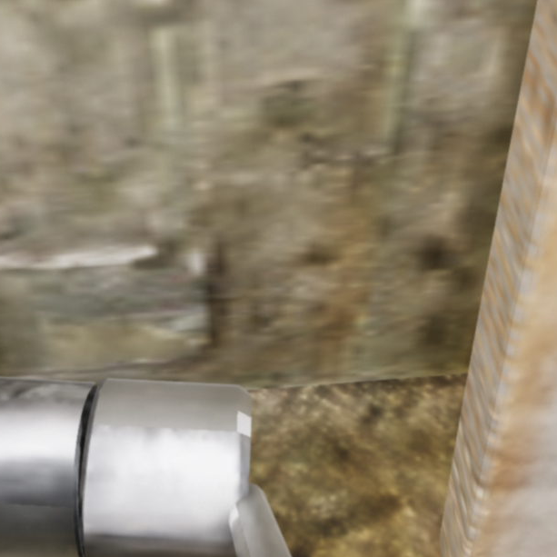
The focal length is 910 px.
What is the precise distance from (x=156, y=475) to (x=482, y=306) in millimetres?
72

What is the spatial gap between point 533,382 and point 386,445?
10.9 cm

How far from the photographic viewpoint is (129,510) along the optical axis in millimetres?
175

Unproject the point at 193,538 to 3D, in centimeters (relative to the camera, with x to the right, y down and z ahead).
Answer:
(-1.6, 5.1, 17.7)

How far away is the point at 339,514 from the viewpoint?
258mm

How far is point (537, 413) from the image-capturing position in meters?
0.175

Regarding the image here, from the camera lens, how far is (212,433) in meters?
0.181

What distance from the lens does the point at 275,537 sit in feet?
0.513

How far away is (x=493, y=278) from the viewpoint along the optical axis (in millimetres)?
171

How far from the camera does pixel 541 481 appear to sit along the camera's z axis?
0.188 m

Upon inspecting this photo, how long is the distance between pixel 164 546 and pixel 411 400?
0.406ft

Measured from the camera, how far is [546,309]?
0.158 m

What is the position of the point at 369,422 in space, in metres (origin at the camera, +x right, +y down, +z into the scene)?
(0.028, 0.044, 0.277)

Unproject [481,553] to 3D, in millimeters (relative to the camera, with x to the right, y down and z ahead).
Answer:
(45, 61, 203)

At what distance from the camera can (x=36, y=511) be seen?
0.177 metres
